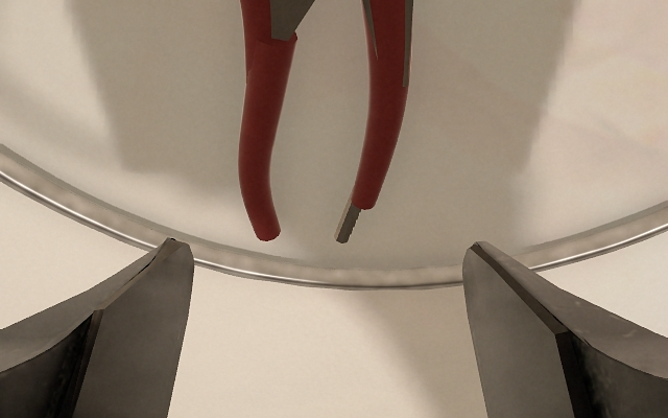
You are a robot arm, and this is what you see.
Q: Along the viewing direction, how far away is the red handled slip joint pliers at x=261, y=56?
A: About 15.6 centimeters
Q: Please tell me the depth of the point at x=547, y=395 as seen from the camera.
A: About 9.5 centimeters
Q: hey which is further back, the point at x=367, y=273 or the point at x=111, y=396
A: The point at x=367, y=273
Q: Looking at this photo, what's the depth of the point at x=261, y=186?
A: About 19.3 centimeters
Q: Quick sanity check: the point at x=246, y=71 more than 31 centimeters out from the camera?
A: No
